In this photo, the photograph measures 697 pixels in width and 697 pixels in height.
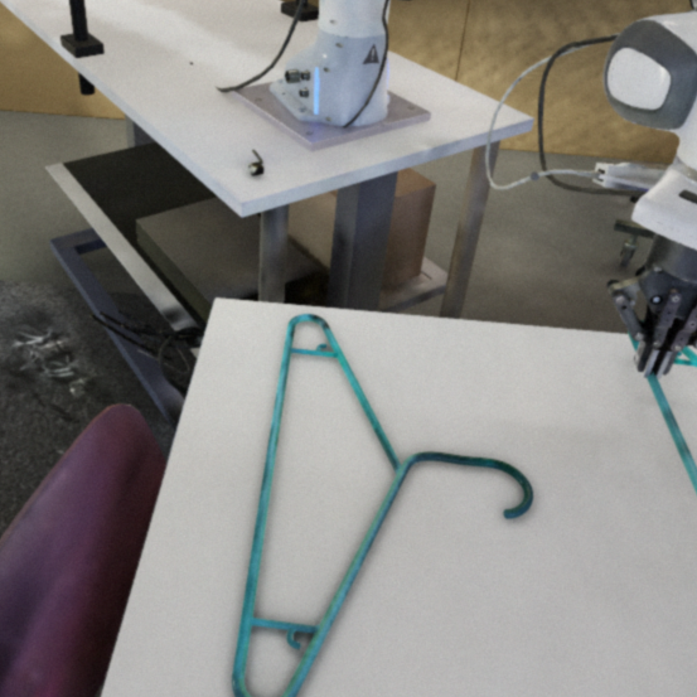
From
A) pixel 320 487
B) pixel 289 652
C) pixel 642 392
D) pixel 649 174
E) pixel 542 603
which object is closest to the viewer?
pixel 289 652

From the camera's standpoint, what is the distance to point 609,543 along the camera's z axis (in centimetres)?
65.5

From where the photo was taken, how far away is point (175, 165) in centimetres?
188.0

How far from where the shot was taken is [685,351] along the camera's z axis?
79.9 centimetres

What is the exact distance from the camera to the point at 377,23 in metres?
1.08

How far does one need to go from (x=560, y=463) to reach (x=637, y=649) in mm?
167

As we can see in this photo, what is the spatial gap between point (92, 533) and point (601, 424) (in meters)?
0.49

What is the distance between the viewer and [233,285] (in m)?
1.41

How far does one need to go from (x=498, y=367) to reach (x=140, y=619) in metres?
0.43

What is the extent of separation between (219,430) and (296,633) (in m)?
0.20

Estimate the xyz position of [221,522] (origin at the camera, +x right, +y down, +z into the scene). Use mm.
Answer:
(-108, 141, 626)

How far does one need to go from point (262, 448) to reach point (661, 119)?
446 mm

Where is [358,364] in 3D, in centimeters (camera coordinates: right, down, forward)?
(0.8, 1.4, 78.6)

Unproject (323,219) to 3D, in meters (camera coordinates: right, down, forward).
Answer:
(-0.053, -0.258, 1.442)

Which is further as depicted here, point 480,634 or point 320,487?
point 320,487

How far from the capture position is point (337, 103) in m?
1.14

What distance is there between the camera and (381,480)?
2.220ft

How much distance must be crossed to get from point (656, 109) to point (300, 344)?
0.41m

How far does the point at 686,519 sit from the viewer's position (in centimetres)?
68.2

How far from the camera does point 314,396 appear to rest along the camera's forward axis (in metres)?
0.74

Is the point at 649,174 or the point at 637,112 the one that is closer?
the point at 637,112

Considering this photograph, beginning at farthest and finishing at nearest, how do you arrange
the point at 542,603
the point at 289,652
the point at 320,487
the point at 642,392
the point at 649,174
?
the point at 642,392
the point at 649,174
the point at 320,487
the point at 542,603
the point at 289,652

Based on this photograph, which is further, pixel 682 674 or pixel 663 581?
pixel 663 581
